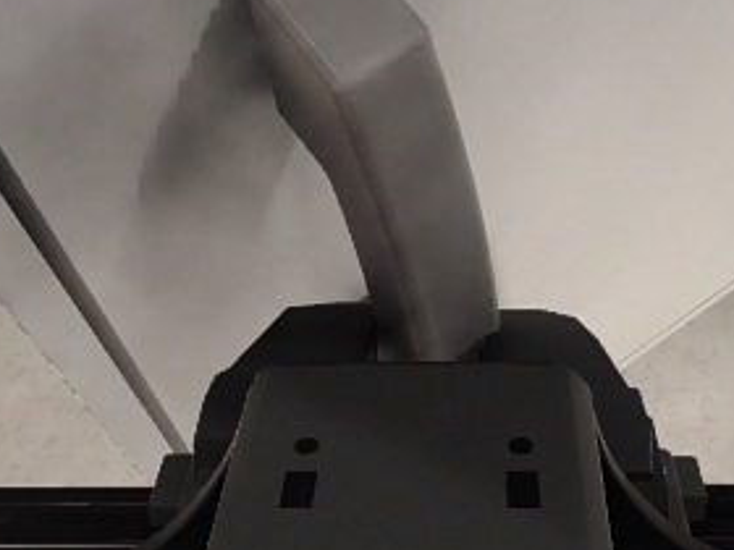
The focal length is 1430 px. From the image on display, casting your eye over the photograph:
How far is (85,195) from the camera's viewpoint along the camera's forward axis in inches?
5.95

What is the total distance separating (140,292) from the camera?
0.581ft

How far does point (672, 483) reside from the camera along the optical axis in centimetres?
14.6

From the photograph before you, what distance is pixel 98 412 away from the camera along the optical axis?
199mm

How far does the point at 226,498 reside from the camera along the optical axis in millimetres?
105

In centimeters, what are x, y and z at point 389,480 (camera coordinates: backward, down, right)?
(-10.4, 1.5, 0.2)

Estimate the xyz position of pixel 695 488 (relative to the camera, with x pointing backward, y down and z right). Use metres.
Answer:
(-0.147, 0.022, 0.034)

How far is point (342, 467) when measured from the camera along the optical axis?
10.5 centimetres

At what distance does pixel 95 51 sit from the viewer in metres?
0.132

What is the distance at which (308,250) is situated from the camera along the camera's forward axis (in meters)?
0.198

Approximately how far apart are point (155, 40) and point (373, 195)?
0.025 meters

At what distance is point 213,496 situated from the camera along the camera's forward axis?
12.4 centimetres

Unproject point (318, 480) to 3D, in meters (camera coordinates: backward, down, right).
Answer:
(-0.104, 0.015, -0.003)
